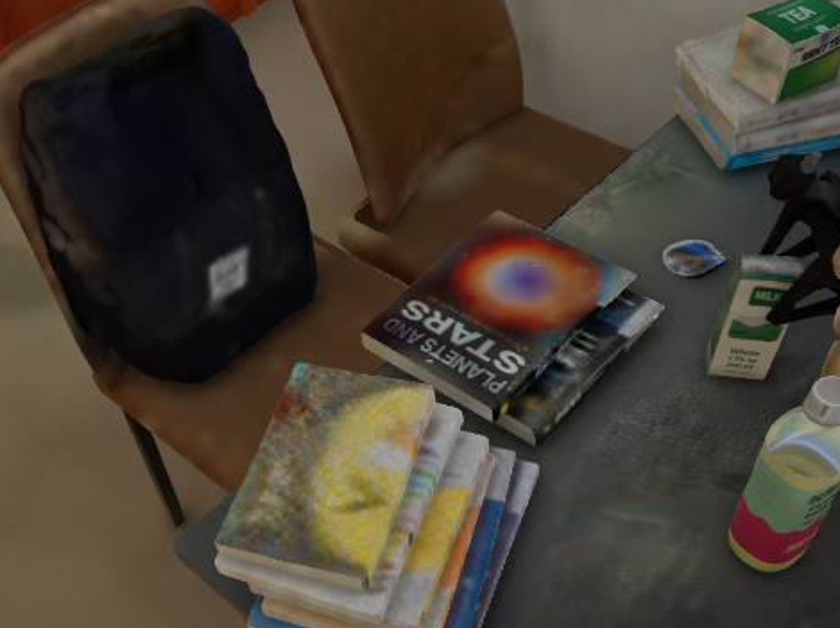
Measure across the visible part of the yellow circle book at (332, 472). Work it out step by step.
Physical size: about 13.1 cm
Endpoints: (260, 446), (401, 497)
Size in the image = sqrt((401 - 260)^2 + (497 - 446)^2) = 150 px
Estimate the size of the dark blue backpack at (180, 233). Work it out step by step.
Physical size: about 45.1 cm
Endpoints: (102, 50), (234, 358)
Size in the image = sqrt((234 - 102)^2 + (358 - 50)^2) = 335 px
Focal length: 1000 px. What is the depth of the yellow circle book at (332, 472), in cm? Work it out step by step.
Distance from the camera = focal length * physical size / size in the image = 1000 * 13.1 / 150 = 87.3 cm
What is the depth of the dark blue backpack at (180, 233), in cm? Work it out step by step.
Distance from the camera = focal length * physical size / size in the image = 1000 * 45.1 / 335 = 134.6 cm
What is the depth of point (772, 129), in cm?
111.0
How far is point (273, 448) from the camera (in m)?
0.86
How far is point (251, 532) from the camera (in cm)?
81.0
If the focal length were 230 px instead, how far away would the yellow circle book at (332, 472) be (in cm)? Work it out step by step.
Distance from the camera = focal length * physical size / size in the image = 230 * 13.1 / 150 = 20.1 cm
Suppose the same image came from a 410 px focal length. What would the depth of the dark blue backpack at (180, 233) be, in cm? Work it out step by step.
Distance from the camera = focal length * physical size / size in the image = 410 * 45.1 / 335 = 55.2 cm
